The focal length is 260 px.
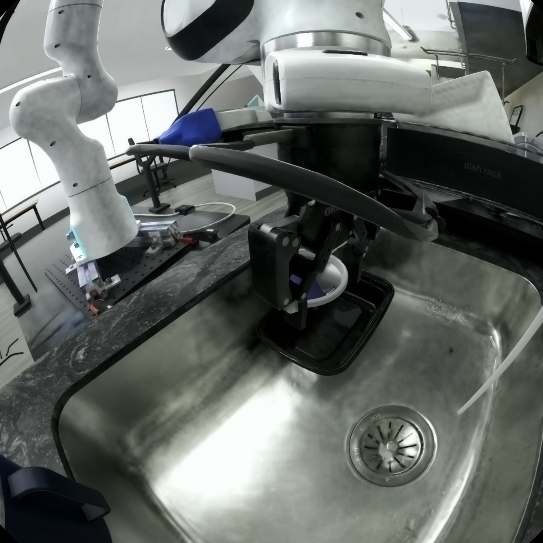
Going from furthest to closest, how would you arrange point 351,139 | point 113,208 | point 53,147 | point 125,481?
point 113,208 > point 53,147 > point 125,481 > point 351,139

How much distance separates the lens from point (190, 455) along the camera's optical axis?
0.865ft

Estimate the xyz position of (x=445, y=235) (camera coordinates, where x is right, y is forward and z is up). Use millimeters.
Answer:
(284, 350, 59)

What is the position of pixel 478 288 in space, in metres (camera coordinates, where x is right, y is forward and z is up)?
(0.340, 0.328, -0.028)

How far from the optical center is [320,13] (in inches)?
3.28

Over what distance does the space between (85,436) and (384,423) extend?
0.38 meters

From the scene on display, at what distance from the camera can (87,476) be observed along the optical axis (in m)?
0.14

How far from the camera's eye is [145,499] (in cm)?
19.6

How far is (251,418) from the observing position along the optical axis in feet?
1.01

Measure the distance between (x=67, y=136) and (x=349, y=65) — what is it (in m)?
0.49

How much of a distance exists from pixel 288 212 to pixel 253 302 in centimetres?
24.4

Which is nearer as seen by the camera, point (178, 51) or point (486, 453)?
point (178, 51)

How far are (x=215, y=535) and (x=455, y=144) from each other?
0.60 metres

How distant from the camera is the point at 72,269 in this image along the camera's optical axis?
51.3 centimetres

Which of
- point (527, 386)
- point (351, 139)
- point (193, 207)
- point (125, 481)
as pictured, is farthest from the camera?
point (193, 207)

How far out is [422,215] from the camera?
0.10m

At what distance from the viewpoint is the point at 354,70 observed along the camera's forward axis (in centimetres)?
7.0

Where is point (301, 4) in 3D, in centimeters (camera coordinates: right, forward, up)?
(1.5, 8.3, 14.3)

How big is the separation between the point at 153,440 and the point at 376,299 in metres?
0.43

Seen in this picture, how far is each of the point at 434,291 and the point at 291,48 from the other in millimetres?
433

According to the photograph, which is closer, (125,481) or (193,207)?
(125,481)

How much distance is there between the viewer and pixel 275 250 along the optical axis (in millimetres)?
151

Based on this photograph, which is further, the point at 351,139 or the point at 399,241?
the point at 399,241
